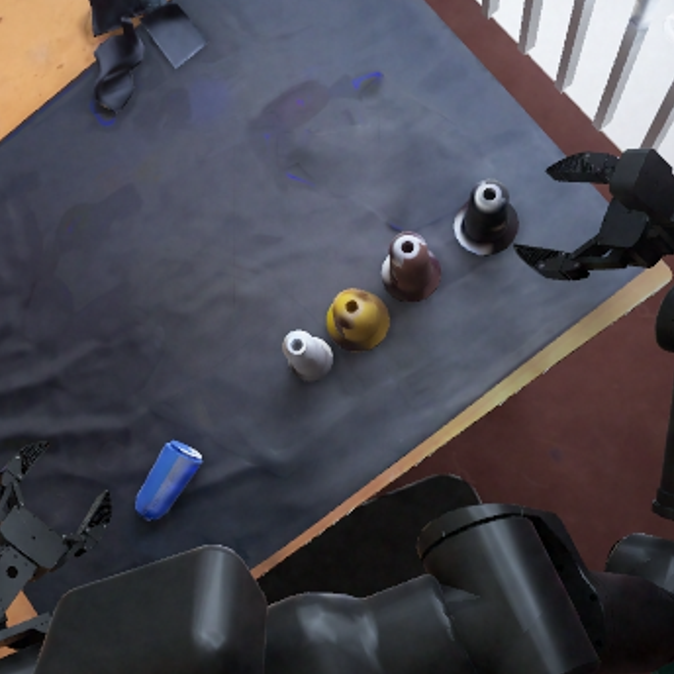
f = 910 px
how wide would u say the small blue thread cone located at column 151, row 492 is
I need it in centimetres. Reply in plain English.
The width of the small blue thread cone located at column 151, row 492 is 5.0 centimetres.
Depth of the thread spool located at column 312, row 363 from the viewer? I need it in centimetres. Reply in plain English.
Along the camera's viewing axis, the thread spool located at column 312, row 363 is 115.4 centimetres out.
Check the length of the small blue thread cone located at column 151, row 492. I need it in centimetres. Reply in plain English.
The estimate for the length of the small blue thread cone located at column 151, row 492 is 11.2 centimetres.
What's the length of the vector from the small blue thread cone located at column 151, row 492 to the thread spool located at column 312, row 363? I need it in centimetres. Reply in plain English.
Taking depth into account, the small blue thread cone located at column 151, row 492 and the thread spool located at column 312, row 363 are 27.3 centimetres apart.
